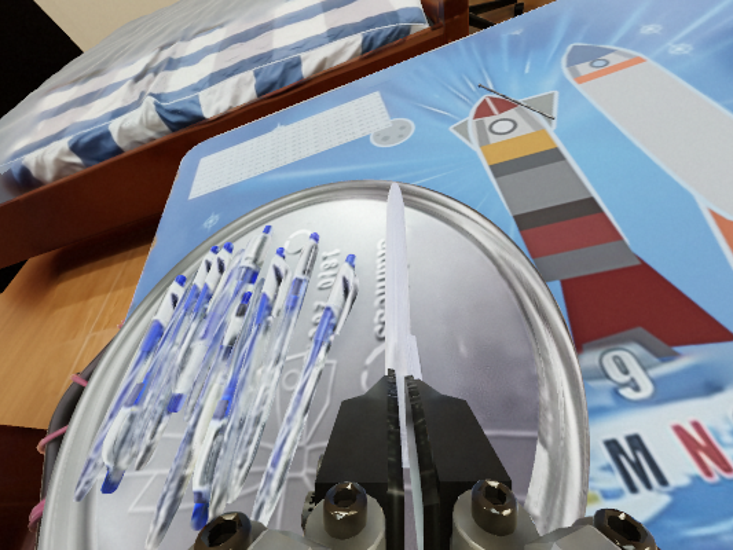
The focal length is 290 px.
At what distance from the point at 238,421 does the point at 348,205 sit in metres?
0.147

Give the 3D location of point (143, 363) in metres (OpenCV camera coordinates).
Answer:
(-0.130, 0.051, 0.181)

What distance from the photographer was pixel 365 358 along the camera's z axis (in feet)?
0.480

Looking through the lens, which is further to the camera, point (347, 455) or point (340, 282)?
point (340, 282)

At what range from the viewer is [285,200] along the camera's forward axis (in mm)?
226

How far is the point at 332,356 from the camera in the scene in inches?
6.01

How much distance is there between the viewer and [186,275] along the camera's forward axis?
221 mm

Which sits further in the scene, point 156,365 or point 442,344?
point 156,365

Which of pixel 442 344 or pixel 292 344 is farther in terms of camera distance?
pixel 292 344

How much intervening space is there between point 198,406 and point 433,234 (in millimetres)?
156

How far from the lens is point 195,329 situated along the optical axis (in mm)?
174

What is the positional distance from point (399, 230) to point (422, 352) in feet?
0.197

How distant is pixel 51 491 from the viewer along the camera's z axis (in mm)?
153

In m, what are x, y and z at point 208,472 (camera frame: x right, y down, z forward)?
(-0.068, 0.086, 0.132)

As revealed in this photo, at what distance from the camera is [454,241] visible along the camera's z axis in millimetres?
165

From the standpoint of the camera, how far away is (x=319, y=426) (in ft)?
0.448

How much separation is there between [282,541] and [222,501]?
5.27 inches

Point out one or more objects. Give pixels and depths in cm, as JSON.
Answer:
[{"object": "finished pen", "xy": [283, 330], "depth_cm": 15.9}]
